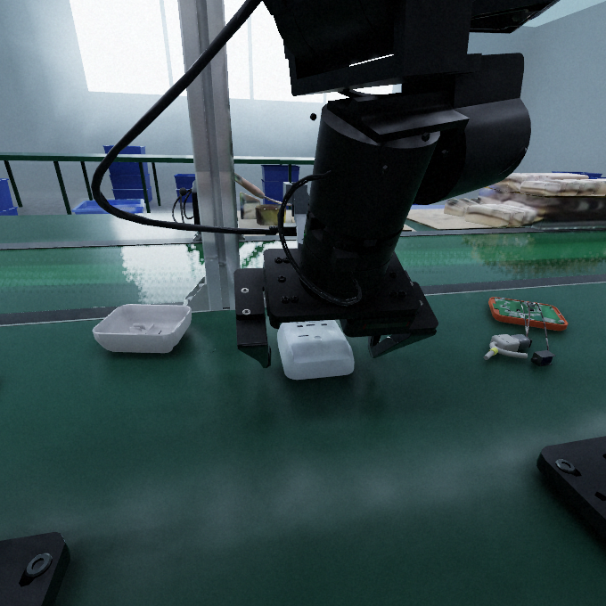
Prompt: delta depth the spot at pixel (545,181) vs the white housing located at (141,322)? I need it in inches.
Response: 22 in

Prompt: Could you estimate how far the green circuit board located at (550,313) is from the camera? I need it in inches.
Response: 16 in

Prompt: Tell me the distance from the camera to the spot at pixel (159,104). I need it in inches.
Response: 6 in

Prompt: camera to the spot at pixel (522,411) distance pls
I need it in inches.
Response: 11 in

Prompt: What's the additional depth of the spot at pixel (453,282) compared with the spot at pixel (176,576)? I need it in inches.
Response: 15 in

Prompt: What is the distance between the camera and the spot at pixel (25,524)? I need it in inches.
Response: 7 in

